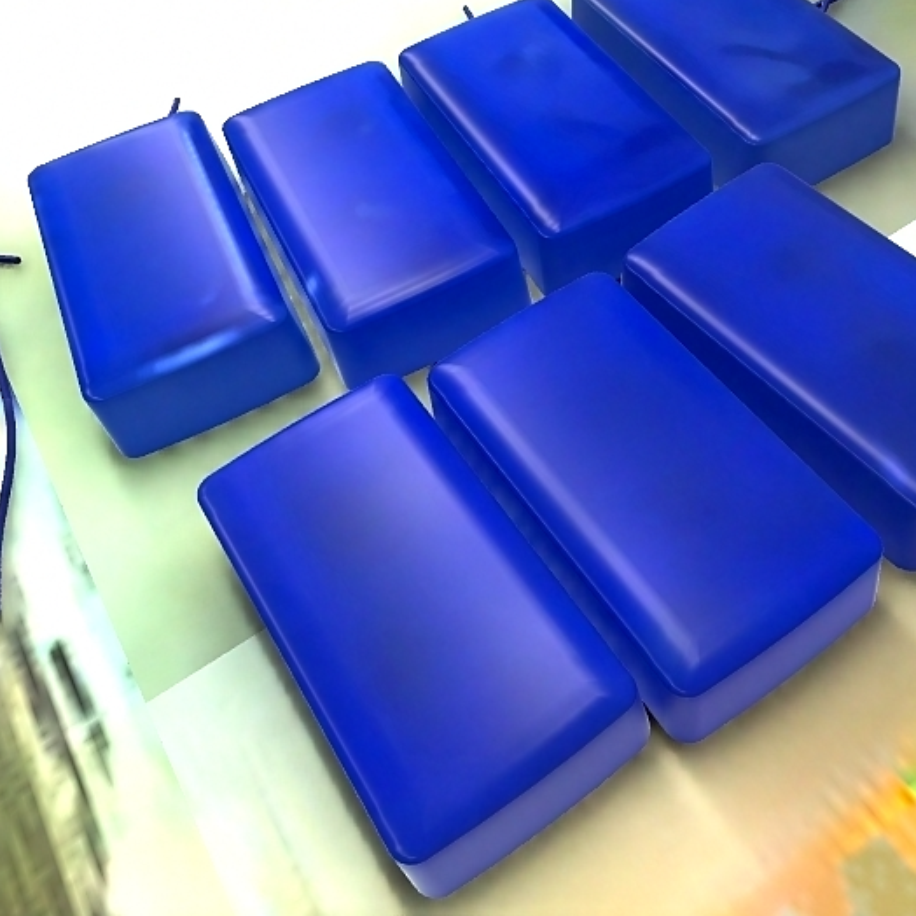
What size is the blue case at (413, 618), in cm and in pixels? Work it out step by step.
Actual size ≈ 14.0 cm
Opposite edges: (286, 428), (550, 824)
Size in pixels = √((550 - 286)² + (824 - 428)²) = 476 px
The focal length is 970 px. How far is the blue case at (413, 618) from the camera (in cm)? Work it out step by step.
Distance from the camera = focal length · actual size / size in pixels = 970 · 14.0 / 476 = 28.5 cm
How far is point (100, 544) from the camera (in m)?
0.328
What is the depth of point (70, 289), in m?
0.349
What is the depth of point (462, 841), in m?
0.237
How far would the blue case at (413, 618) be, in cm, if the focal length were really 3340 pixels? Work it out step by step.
Distance from the camera = focal length · actual size / size in pixels = 3340 · 14.0 / 476 = 98.2 cm
